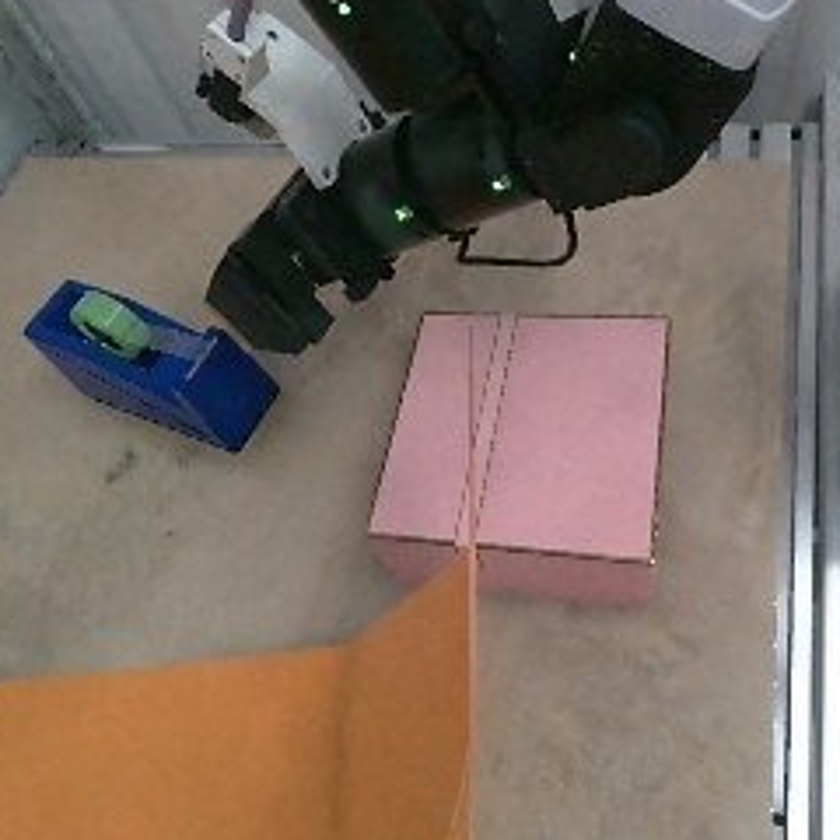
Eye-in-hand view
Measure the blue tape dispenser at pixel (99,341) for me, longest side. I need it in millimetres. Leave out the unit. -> 162
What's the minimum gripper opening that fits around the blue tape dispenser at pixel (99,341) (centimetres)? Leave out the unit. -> 7
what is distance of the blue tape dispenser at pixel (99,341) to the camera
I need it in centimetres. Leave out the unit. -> 45
